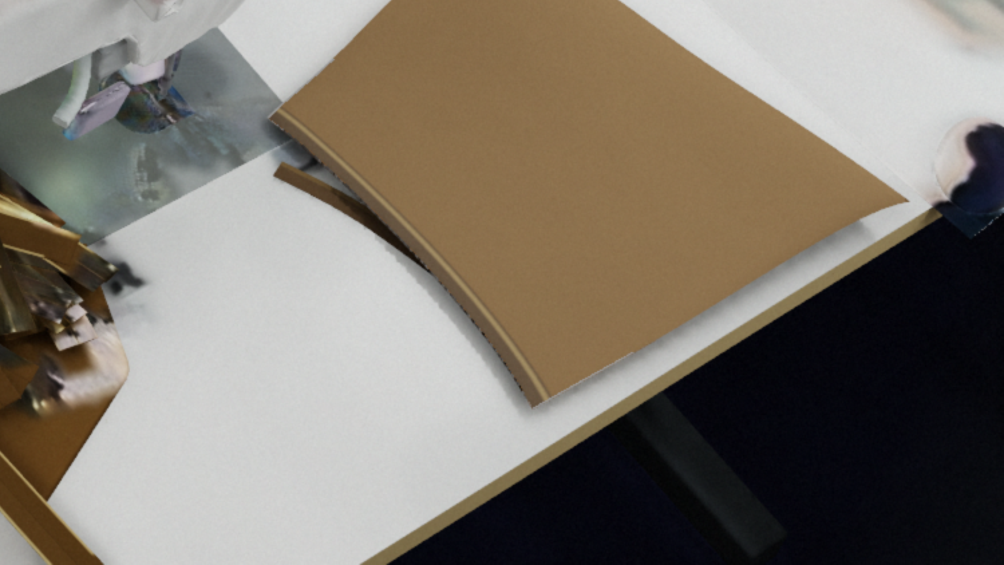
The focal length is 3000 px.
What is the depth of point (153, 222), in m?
2.051
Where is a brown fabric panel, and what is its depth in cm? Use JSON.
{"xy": [482, 114], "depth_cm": 213.4}
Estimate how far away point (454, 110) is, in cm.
213.4
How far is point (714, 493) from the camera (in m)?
2.800
